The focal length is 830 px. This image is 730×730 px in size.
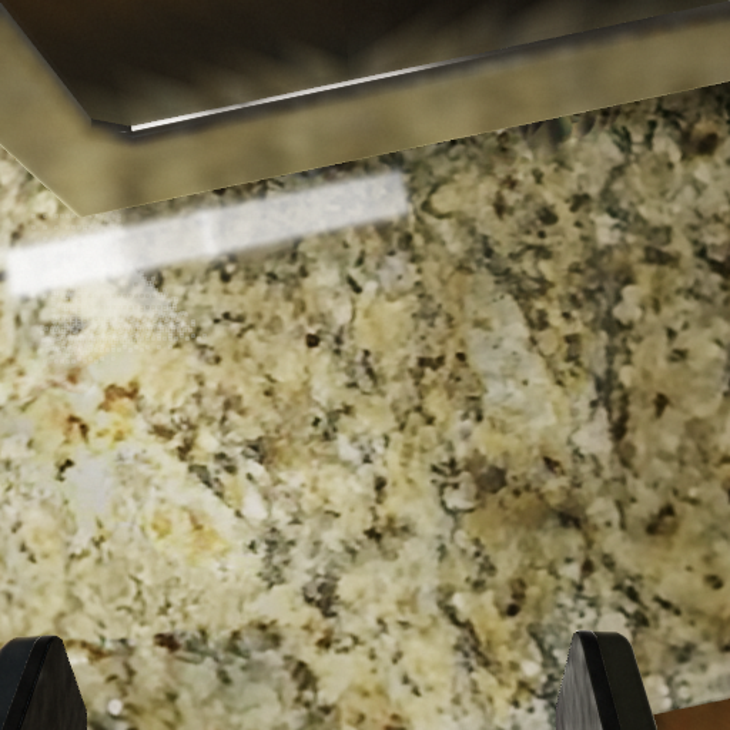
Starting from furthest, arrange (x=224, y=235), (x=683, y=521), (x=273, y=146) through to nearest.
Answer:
(x=224, y=235) > (x=683, y=521) > (x=273, y=146)

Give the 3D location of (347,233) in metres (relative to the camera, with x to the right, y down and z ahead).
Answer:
(-0.006, -0.045, 0.281)

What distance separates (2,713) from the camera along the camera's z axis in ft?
0.30

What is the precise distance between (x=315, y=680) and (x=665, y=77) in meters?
0.21

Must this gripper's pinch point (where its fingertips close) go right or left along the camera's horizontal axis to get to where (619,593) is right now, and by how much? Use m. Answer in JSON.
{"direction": "right", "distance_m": 0.085}

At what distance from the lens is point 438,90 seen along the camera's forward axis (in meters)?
0.23

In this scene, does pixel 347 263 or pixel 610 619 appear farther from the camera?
pixel 347 263

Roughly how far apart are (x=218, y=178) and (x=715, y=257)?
0.535ft

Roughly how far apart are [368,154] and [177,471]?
4.64 inches

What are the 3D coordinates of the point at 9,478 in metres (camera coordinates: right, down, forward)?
(-0.116, 0.037, 0.271)

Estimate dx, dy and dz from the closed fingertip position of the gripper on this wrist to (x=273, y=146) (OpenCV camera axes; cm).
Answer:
(-2.0, -9.9, 12.7)

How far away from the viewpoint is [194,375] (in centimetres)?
27.5

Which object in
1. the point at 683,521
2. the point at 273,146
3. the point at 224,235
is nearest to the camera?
the point at 273,146

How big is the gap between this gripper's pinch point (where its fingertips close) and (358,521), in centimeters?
15.3

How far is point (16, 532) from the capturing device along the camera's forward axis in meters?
0.27

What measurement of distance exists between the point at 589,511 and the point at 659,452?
29mm

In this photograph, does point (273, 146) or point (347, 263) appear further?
point (347, 263)

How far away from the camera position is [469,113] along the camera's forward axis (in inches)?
9.65

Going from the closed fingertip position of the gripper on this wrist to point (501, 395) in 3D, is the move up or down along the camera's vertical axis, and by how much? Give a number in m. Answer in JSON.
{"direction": "up", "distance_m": 0.027}

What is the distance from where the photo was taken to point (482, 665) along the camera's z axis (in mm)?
256

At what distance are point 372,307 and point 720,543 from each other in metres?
0.13

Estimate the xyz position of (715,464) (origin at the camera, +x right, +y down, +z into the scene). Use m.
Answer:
(0.111, 0.031, 0.264)

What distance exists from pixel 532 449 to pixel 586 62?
4.61 inches

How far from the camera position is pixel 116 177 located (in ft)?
0.78

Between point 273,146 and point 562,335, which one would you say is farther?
point 562,335

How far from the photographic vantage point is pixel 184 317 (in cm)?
27.8

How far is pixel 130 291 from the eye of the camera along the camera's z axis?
280mm
